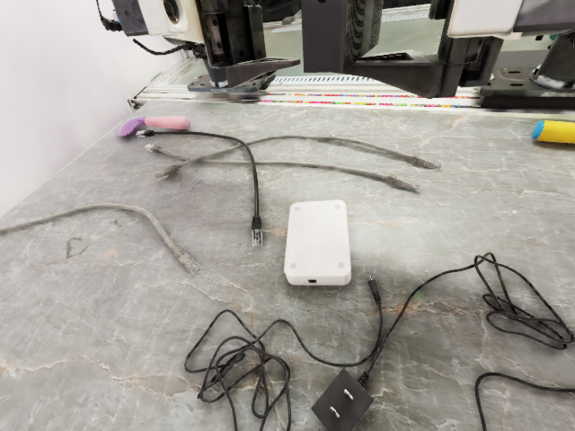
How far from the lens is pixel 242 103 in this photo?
58.0cm

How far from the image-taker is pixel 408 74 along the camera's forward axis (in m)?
0.166

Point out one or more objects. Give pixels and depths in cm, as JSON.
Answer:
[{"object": "black power adapter", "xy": [337, 400], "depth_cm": 16.7}, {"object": "grey network cable", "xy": [436, 162], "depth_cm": 33.8}, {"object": "white box", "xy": [324, 234], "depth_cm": 28.2}]

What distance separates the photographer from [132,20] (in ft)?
0.671

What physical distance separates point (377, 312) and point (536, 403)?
0.120m

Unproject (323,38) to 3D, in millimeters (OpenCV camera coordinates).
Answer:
(21, -104, 147)

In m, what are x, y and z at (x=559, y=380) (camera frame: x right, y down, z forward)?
(0.205, 0.124, 0.189)

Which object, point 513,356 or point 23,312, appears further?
point 23,312

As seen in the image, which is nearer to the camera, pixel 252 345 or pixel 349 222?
pixel 252 345

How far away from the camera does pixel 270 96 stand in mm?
574

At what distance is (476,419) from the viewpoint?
184 millimetres

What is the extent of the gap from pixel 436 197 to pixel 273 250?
0.213 meters

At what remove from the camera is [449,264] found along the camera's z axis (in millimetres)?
258

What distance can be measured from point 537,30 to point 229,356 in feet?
0.952

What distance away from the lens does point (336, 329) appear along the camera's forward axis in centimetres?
24.0

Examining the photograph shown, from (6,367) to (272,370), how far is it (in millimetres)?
303

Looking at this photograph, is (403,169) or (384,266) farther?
(403,169)

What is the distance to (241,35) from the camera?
28.2 cm
